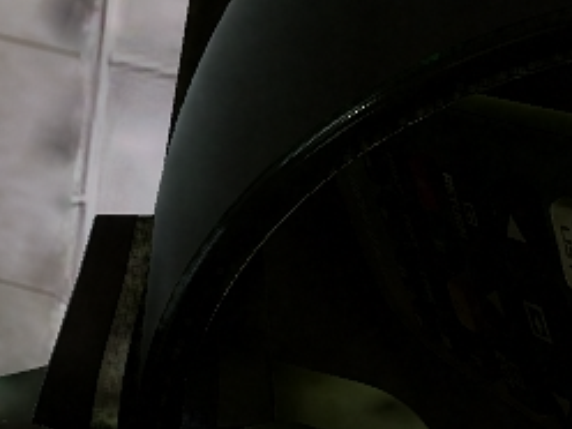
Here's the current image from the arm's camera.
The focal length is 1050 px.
Question: What is the distance between the camera and point <365, 420>?
Answer: around 83 millimetres

Question: What is the distance between the camera and point <215, 275>?
Answer: around 80 millimetres

Question: What is the distance between the camera and point <351, 111>?
Answer: around 73 millimetres

Question: What is the distance between the camera and point <400, 388>?
Answer: around 170 millimetres

Question: What is the distance between the camera and point <370, 181>?
Answer: around 151 millimetres

Question: What is the distance between the camera and point <104, 337>?
Answer: around 87 millimetres

Question: Give me the direct distance from point <370, 181> to point <400, 388>.
Answer: around 39 millimetres

Question: Is the gap between the camera and point <238, 123> smaller than 120 millimetres? Yes or no?
Answer: yes

